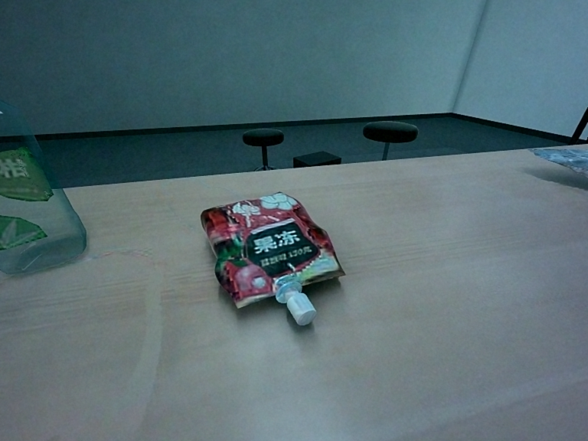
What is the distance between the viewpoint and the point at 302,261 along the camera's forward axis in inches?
7.20

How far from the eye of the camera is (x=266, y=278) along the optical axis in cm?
17.0

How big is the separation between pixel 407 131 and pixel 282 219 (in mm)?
1460

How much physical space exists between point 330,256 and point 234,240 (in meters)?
0.07

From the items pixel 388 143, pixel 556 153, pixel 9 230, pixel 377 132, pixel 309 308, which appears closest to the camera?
pixel 309 308

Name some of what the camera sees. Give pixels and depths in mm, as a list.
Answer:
- stool (405, 131): 1402 mm
- red jelly drink pouch (244, 234): 192 mm

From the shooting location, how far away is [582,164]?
33.4 cm

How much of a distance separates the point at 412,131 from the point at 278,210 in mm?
1475

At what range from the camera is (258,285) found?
0.17 m

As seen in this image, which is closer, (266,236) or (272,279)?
(272,279)

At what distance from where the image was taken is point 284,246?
0.19 meters

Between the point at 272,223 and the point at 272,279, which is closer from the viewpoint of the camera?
the point at 272,279

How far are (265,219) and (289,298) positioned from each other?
7.1 centimetres

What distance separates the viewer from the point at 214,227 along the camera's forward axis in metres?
0.20

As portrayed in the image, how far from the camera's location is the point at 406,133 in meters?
1.40

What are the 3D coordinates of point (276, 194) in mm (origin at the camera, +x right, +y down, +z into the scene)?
(-18, -25, 243)

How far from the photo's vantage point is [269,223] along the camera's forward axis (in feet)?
0.66

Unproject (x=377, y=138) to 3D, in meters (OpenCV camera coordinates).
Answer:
(0.494, -0.481, 1.445)
